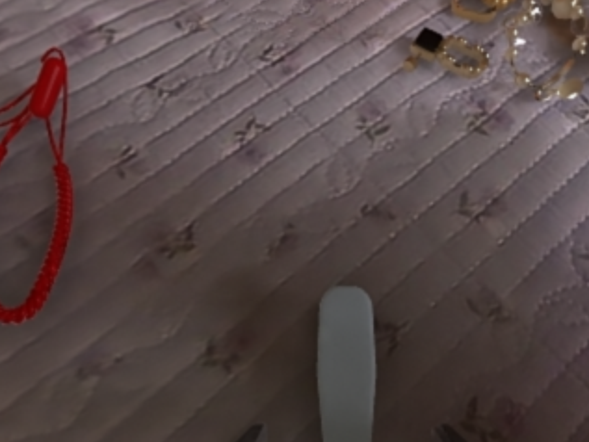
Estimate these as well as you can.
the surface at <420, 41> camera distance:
0.157 meters
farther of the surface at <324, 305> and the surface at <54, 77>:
The surface at <54, 77>
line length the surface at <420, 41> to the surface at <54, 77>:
0.120 meters
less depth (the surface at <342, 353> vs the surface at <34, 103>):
The surface at <342, 353>
